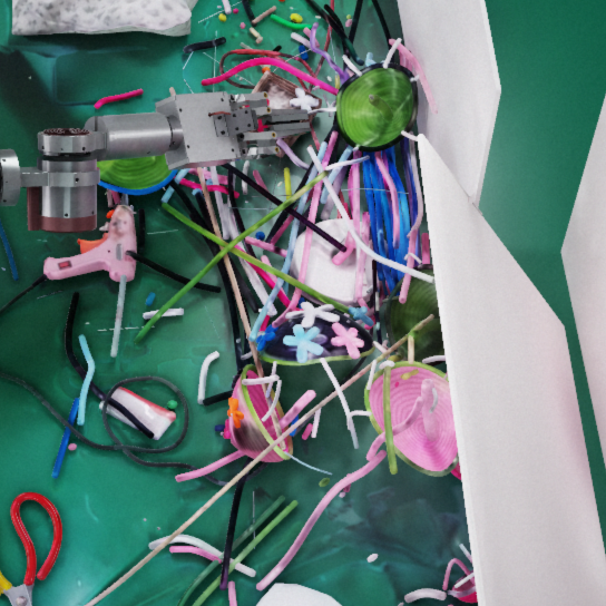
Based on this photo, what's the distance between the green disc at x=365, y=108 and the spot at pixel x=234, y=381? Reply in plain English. Best guess: 0.43 m.
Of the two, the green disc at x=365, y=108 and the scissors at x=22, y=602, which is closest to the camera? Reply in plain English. The scissors is nearer.
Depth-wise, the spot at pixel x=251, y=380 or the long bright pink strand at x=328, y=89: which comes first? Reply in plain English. It's the spot at pixel x=251, y=380.
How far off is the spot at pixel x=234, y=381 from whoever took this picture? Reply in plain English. Depth: 1.78 m.
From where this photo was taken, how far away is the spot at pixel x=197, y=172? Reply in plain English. That's 1.99 m.
